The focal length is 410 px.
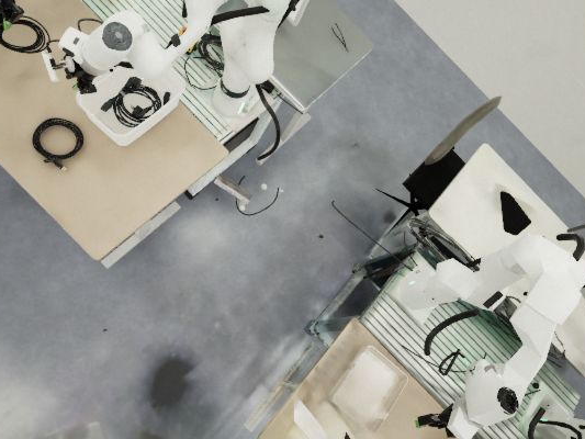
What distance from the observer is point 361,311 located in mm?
2518

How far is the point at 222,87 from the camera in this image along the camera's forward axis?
63.35 inches

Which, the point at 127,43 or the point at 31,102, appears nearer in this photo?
the point at 127,43

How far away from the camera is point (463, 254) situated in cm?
191.6

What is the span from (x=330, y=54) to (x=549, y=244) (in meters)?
1.295

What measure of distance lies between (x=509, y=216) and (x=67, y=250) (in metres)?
2.089

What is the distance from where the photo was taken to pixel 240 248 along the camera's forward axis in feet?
7.782

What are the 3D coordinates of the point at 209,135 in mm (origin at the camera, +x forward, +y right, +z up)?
(1535, -316, 317)

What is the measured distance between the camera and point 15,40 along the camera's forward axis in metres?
1.402

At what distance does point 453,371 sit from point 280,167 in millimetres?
1516

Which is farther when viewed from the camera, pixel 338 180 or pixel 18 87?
pixel 338 180

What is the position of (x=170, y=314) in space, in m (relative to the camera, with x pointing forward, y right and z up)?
(2.141, -0.645, -0.502)

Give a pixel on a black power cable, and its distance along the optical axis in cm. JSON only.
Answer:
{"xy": [137, 113], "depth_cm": 143.1}

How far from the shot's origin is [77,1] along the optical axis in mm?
1518

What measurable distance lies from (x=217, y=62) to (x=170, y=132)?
1.589 feet

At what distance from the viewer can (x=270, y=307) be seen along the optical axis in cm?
233.2

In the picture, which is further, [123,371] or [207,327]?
[207,327]

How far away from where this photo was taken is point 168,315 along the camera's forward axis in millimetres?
2136
